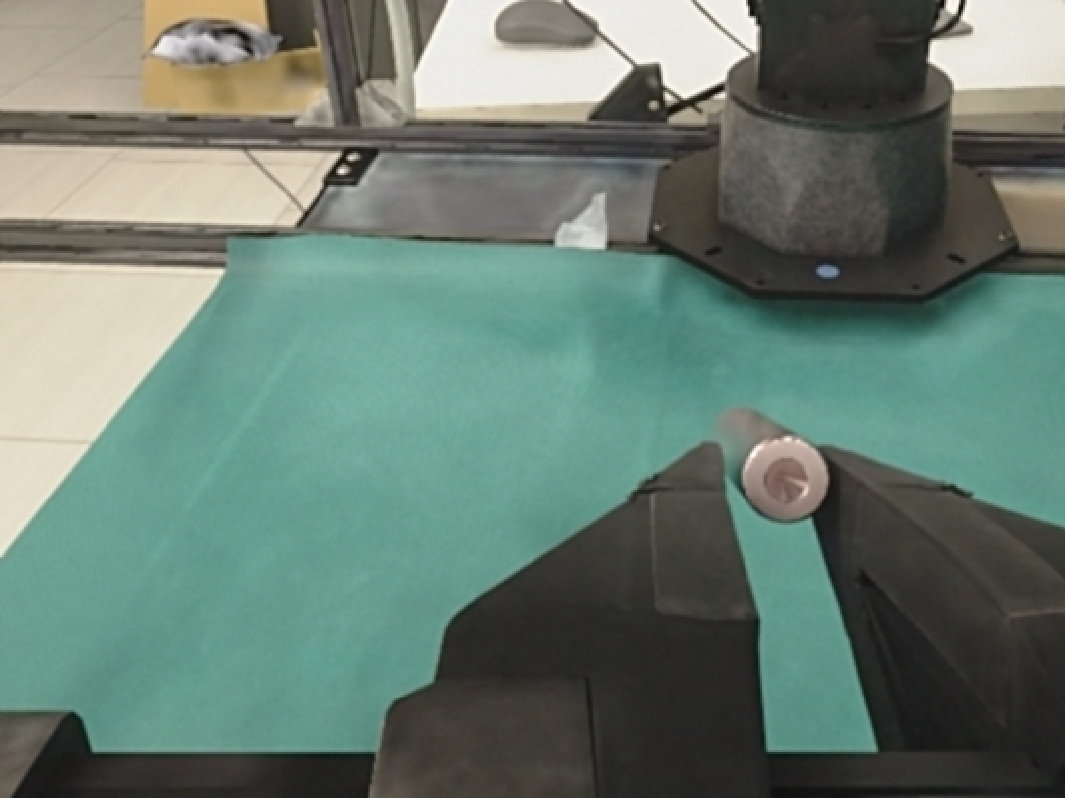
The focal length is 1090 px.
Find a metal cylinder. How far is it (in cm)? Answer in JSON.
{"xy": [767, 478], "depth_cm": 14.5}
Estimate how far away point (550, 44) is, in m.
1.02
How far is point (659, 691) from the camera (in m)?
0.08
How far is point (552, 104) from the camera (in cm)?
89.9
